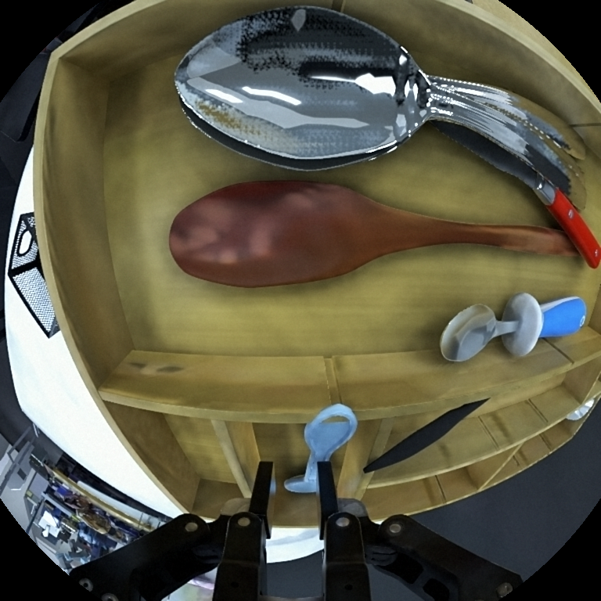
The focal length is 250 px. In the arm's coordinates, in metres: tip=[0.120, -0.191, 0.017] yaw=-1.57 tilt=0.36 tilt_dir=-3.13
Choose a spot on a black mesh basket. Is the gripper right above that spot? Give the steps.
Black mesh basket: at (38, 264)
Where the gripper would land: (295, 430)
Error right in the picture ≈ -0.359 m
Error up in the picture ≈ 0.093 m
Picture right, in the arm's axes = (cos(yaw), sin(yaw)) = (cos(-1.57), sin(-1.57)) = (0.001, -1.000)
Picture up, in the arm's axes = (-sin(yaw), cos(yaw)) = (1.000, 0.001)
Move = error right × picture right + error up × picture up = -0.359 × (0.001, -1.000) + 0.093 × (1.000, 0.001) = (0.093, 0.359) m
New position = tip + move = (0.120, -0.191) + (0.093, 0.359) = (0.213, 0.168) m
Distance to move = √(0.093² + 0.359²) = 0.371 m
Lined up (within 0.02 m)? 0.371 ≥ 0.02, so no
